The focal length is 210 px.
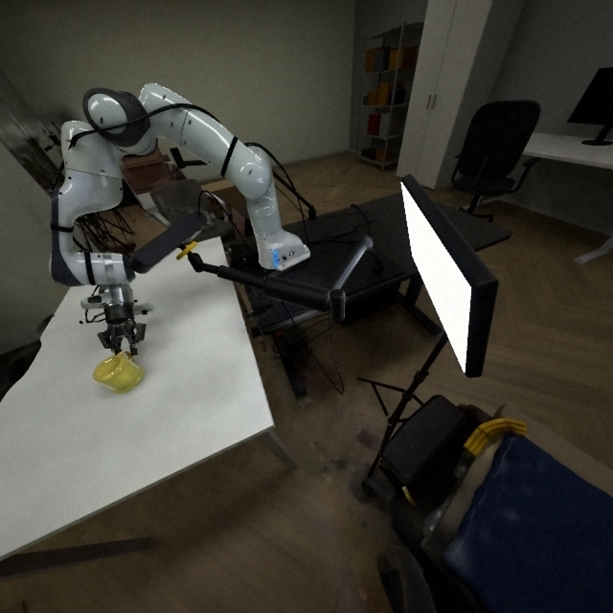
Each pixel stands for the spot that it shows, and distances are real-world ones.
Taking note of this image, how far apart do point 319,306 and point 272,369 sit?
1.199m

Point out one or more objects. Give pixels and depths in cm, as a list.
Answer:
- light stand tripod (417, 378): 75.6 cm
- yellow mug (115, 366): 63.9 cm

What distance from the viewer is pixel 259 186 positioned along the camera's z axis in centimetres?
60.2

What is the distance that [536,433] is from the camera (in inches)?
26.50

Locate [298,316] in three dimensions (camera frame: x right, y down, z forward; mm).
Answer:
(-28, 35, 743)

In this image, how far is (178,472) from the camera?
1.705 ft

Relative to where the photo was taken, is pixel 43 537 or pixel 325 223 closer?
pixel 43 537

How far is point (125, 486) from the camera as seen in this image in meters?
0.502

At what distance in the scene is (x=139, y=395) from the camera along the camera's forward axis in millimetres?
659

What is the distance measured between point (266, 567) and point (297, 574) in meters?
0.128

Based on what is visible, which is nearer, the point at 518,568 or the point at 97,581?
the point at 518,568

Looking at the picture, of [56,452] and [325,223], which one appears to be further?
[325,223]

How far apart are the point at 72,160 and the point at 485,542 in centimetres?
134.5

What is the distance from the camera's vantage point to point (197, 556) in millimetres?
910

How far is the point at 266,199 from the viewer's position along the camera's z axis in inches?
29.08

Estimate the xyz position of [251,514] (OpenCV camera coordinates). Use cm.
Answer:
(-25.5, 96.3, 98.5)

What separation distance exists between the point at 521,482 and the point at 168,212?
2.761 metres

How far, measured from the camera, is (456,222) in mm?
1068
